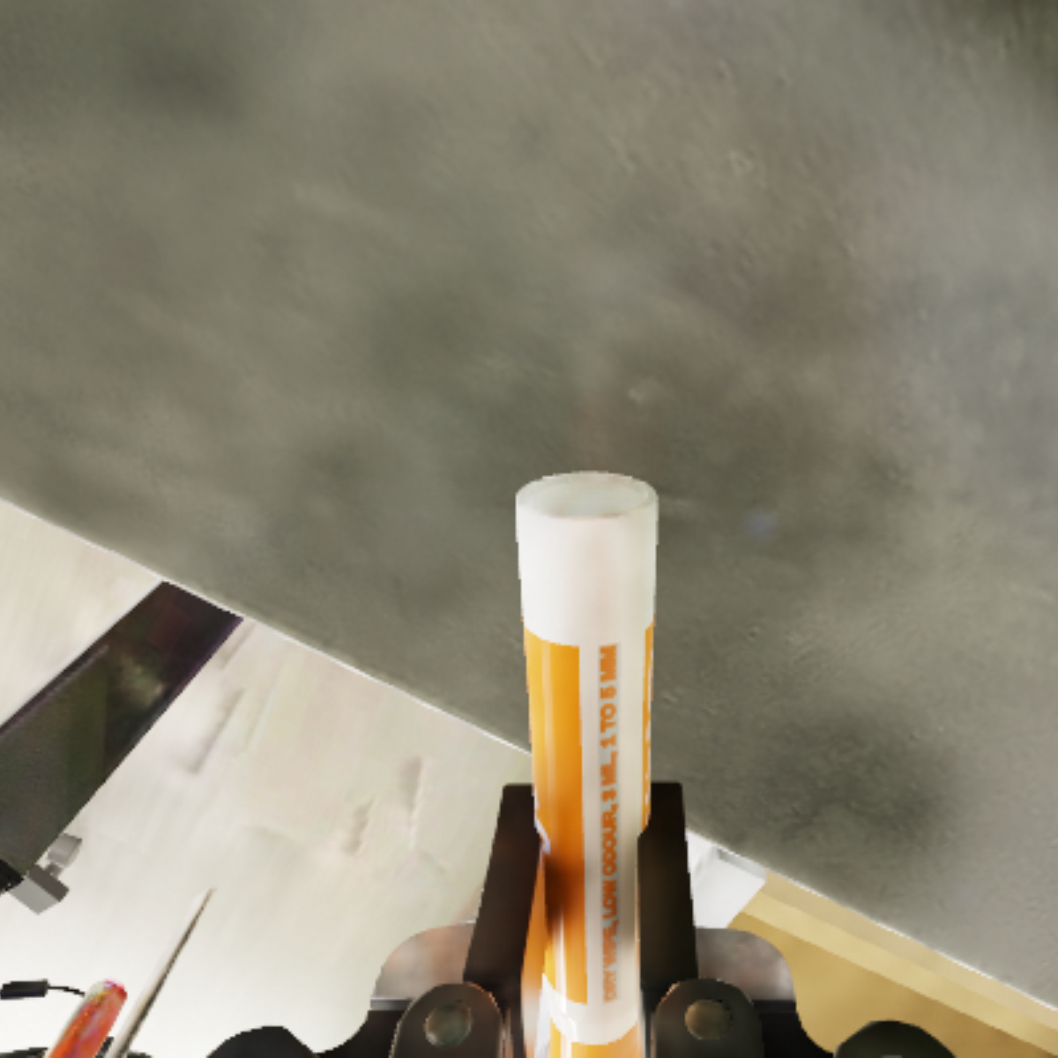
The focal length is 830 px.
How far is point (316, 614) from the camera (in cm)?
18.7
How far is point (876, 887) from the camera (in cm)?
21.8
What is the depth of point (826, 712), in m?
0.196
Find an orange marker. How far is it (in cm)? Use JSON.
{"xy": [609, 667], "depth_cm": 10.6}
